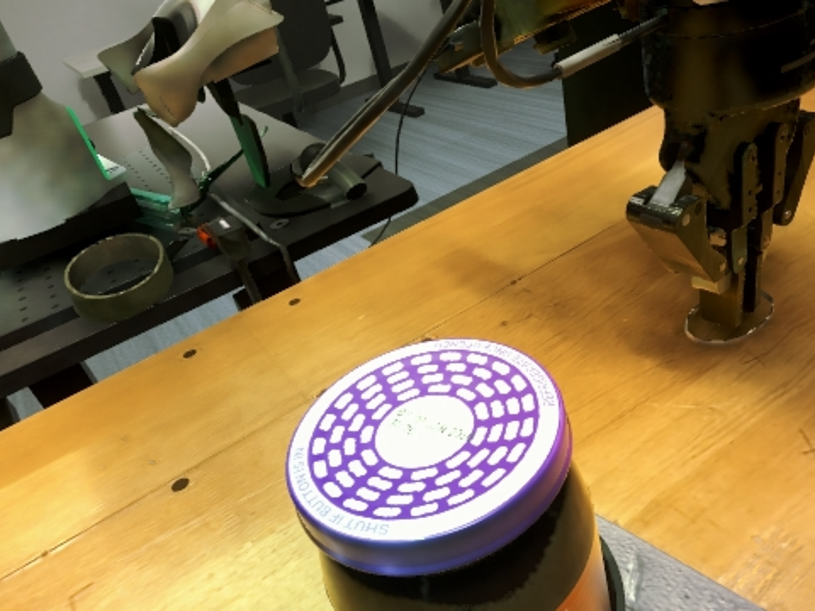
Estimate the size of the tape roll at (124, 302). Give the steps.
Real size ~ 9.4 cm
Opposite edges: (69, 295), (174, 256)
Size in pixels = sqrt((174 - 69)**2 + (295 - 256)**2) = 112 px
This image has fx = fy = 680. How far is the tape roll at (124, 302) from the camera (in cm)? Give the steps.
Depth = focal length * real size / size in pixels = 680 * 9.4 / 112 = 57.1 cm
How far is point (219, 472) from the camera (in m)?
0.36
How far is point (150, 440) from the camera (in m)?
0.40
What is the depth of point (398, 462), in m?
0.15
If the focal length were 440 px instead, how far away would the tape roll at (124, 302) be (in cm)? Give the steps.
Depth = focal length * real size / size in pixels = 440 * 9.4 / 112 = 36.9 cm
